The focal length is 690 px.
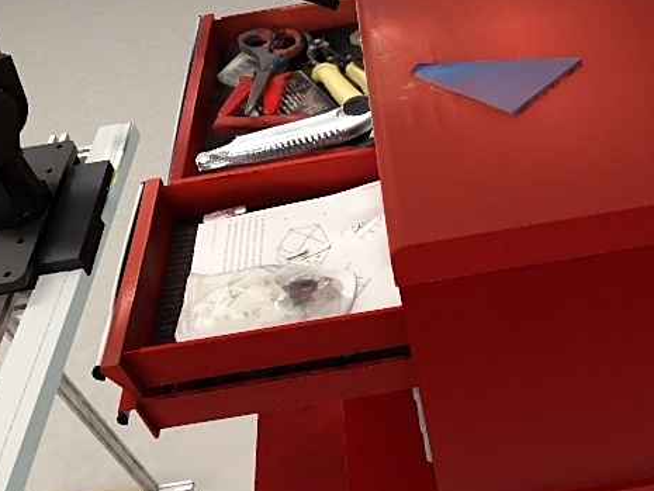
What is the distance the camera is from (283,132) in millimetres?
628

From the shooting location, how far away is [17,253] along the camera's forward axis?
2.062 feet

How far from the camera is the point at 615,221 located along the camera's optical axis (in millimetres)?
321

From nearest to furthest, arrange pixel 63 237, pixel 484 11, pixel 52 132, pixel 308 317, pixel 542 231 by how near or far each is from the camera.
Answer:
1. pixel 542 231
2. pixel 308 317
3. pixel 484 11
4. pixel 63 237
5. pixel 52 132

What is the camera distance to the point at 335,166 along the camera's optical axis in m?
0.525

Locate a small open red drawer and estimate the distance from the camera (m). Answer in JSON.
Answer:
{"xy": [135, 297], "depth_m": 0.456}

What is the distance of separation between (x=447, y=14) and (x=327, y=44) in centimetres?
30.5

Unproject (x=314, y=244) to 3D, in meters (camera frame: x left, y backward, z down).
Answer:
(0.009, -0.499, -0.001)

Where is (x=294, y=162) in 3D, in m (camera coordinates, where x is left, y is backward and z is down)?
(0.024, -0.523, -0.062)

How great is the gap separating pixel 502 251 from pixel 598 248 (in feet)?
0.163

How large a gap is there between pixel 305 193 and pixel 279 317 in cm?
13.1

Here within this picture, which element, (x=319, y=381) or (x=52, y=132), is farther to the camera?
(x=52, y=132)

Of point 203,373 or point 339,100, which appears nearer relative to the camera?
point 203,373

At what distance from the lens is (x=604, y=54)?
0.409m

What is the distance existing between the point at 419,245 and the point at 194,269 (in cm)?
22.5

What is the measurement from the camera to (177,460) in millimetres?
1502

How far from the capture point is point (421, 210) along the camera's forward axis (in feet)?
1.127

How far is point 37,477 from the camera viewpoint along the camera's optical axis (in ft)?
5.085

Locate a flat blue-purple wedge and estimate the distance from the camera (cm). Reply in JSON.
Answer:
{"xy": [502, 90], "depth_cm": 39.7}
